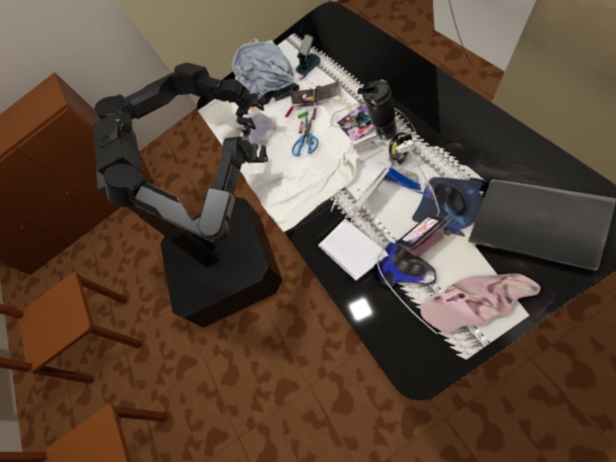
Give the depth of the pink patterned cloth seen at column 482, row 299 relative to the camera. I need it in meters. 1.26m
Of the two, the grey laptop seen at column 565, row 221 and the white spiral notepad seen at column 337, row 247, which is closest to the camera? the grey laptop
distance camera the spot at column 409, row 443
I need it in meters. 1.81m
I'd like the distance from the camera to the spot at column 420, row 103. I need it in meters. 1.69m
Distance of the pink patterned cloth seen at column 482, row 299 relative to the grey laptop seen at column 565, row 221 (meters)? 0.34m
Let me know the depth of the spot at column 160, row 416. I need it in meters. 2.15m
How much farther away does the spot at column 139, row 106 sit than the spot at column 218, row 231 (meters)? 0.30m
What distance separates the spot at column 317, row 273 from the white spiral notepad seen at column 337, row 247 (meters)? 0.12m
